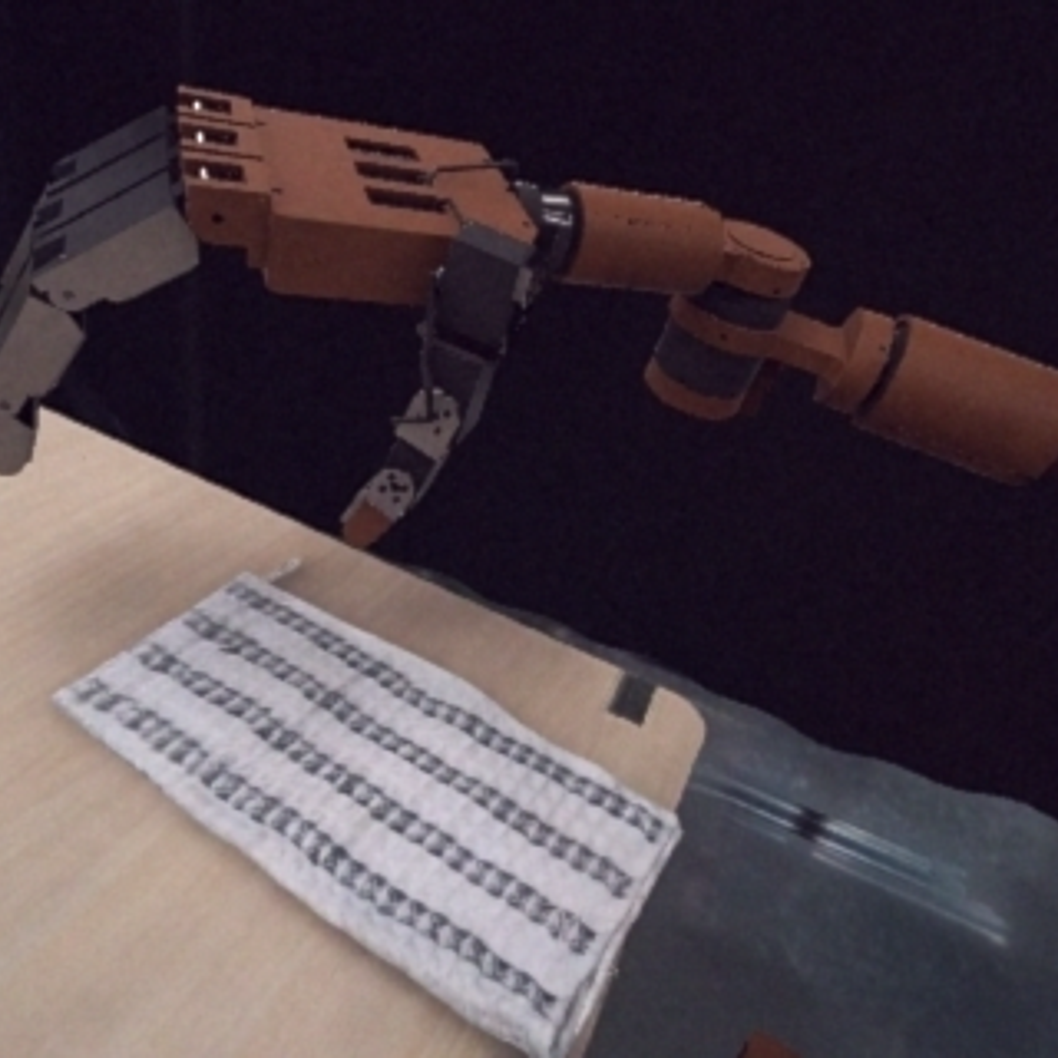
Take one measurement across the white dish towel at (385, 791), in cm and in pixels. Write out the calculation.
Real size ≈ 27.6 cm
Endpoints: (152, 634), (617, 948)
Size in the image = √((617 − 152)² + (948 − 634)²) = 561 px
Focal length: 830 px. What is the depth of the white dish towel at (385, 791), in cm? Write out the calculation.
Distance = focal length × real size / size in the image = 830 × 27.6 / 561 = 40.8 cm
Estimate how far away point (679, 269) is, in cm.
45.5
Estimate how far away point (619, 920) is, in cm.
34.6
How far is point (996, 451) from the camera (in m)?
0.491
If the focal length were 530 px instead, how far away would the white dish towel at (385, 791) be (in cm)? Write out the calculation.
Distance = focal length × real size / size in the image = 530 × 27.6 / 561 = 26.1 cm
